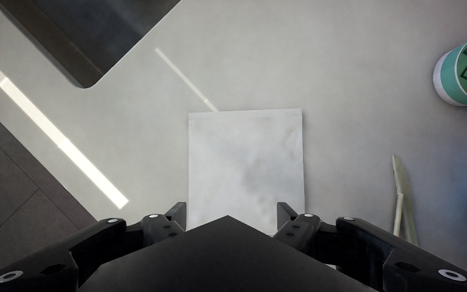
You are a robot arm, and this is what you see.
planar end effector move to pixel (342, 95):
0.119 meters to the right, 0.107 meters up
fingertips → the pale utensil:
0.200 meters
the long stick located at (399, 202) offset from the fingertips along pointing direction:
0.061 meters
